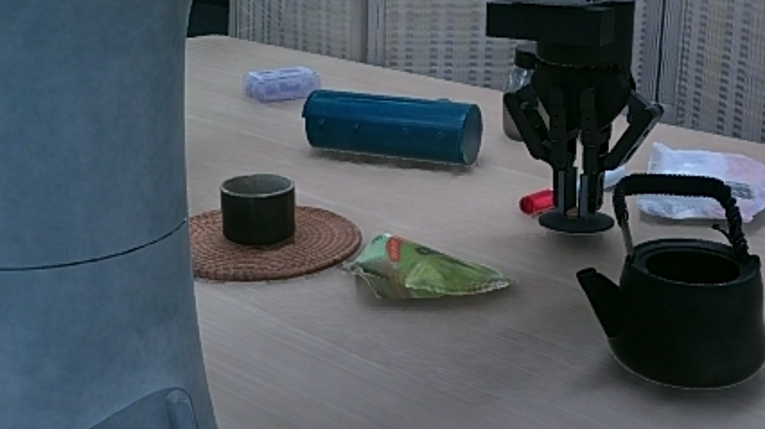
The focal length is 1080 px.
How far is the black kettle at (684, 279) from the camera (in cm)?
62.1
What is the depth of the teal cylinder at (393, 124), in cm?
109.2
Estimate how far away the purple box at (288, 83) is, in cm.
132.9
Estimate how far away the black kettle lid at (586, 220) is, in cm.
86.4
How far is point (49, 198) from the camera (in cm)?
38.5
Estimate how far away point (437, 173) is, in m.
1.050
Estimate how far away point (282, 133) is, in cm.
118.7
